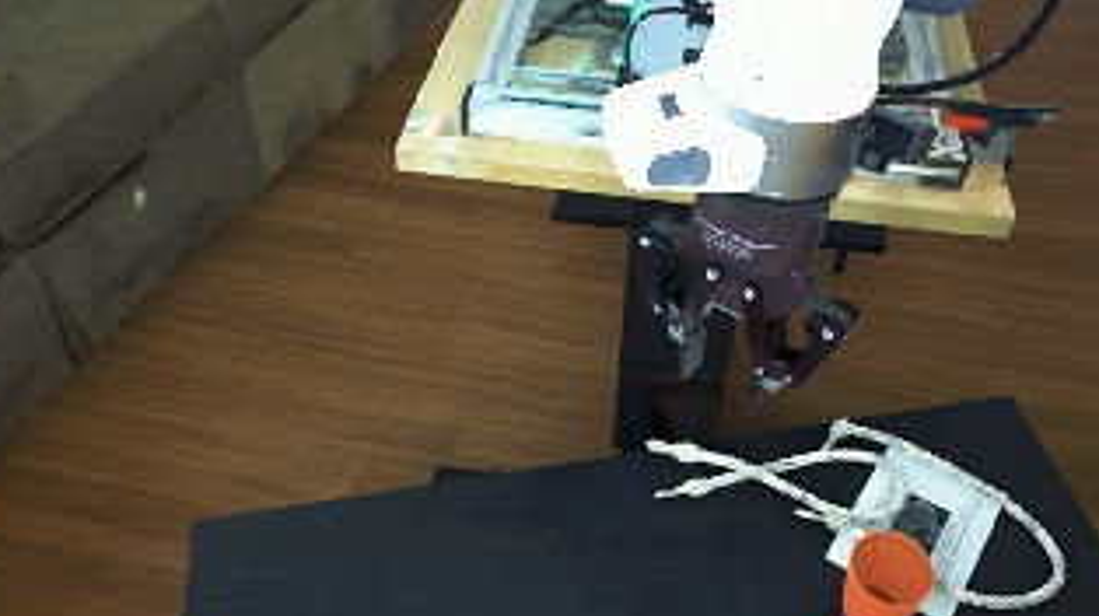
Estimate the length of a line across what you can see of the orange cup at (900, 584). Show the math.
True size ≈ 8.3 cm
Endpoints: (844, 584), (934, 584)
Apparent size = 934 - 844 = 90 px
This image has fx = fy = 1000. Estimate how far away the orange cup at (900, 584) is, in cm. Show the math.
Distance from the camera = focal length · true size / apparent size = 1000 · 8.3 / 90 = 92.2 cm
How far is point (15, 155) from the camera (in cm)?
140.8
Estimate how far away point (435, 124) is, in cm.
101.0
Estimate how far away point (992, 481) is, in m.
1.076
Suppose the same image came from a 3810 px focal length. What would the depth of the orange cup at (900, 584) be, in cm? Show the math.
Distance from the camera = focal length · true size / apparent size = 3810 · 8.3 / 90 = 351.4 cm
